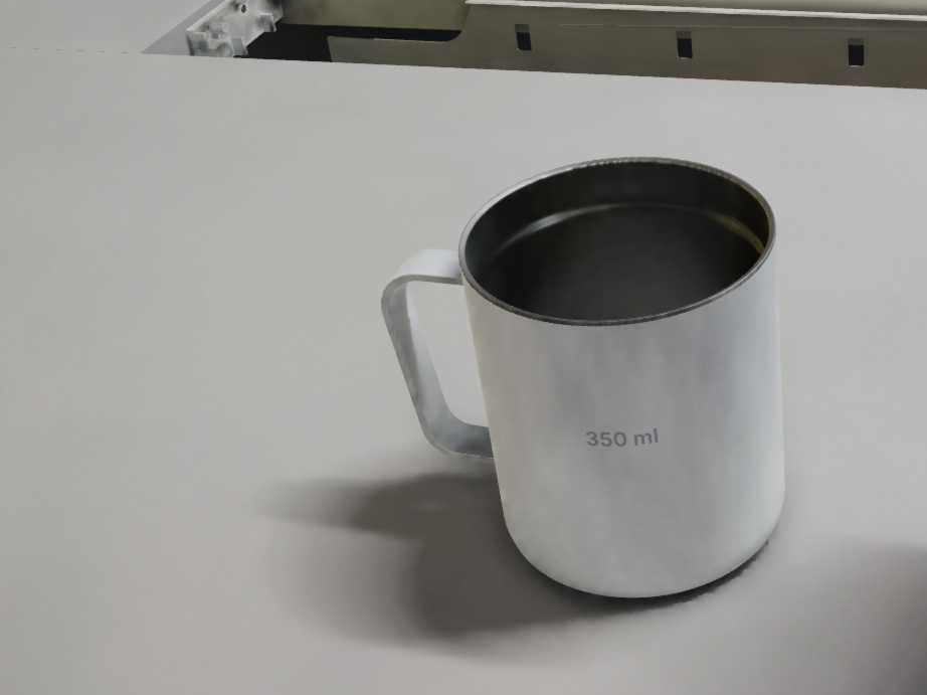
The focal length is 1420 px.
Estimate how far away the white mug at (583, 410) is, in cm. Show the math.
Actual span ≈ 12.0 cm
Endpoints: (575, 163), (589, 592)
Span in pixels = √((589 - 575)² + (592 - 163)²) = 429 px
Depth = focal length × actual span / span in pixels = 1420 × 12.0 / 429 = 39.7 cm
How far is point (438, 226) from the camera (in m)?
0.58
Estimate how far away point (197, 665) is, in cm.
38.4
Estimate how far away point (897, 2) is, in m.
0.78
